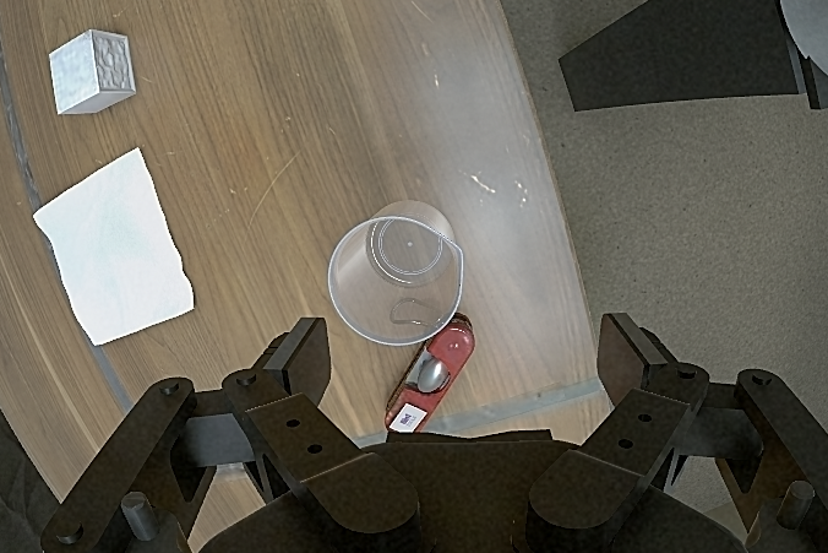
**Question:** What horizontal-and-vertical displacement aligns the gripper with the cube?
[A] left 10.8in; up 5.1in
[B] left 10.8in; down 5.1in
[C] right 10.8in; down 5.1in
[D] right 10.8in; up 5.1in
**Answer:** [A] left 10.8in; up 5.1in

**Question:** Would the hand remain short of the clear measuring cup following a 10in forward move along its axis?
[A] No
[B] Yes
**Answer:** [A] No

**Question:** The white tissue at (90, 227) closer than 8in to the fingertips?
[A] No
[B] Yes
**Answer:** [A] No

